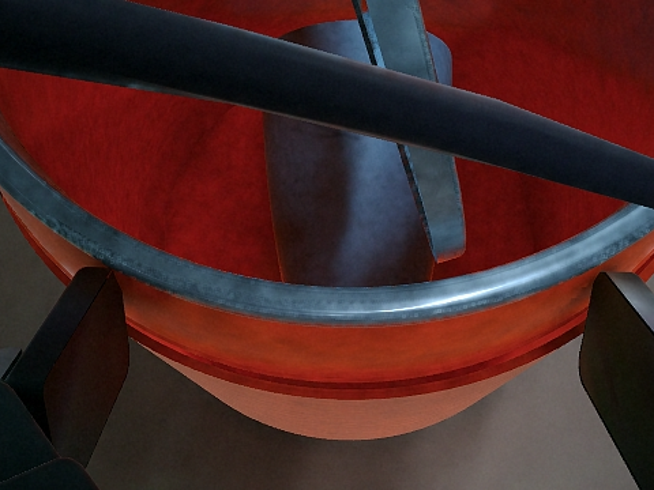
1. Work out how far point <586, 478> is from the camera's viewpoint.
306 millimeters
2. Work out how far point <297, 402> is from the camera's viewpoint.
160 millimeters
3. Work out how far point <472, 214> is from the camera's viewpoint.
332 millimeters
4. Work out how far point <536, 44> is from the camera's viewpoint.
280 millimeters
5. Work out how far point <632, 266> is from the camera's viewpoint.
143 millimeters
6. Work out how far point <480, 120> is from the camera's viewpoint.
53 millimeters
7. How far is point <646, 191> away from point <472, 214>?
267 millimeters
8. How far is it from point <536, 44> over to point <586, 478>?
177 millimeters
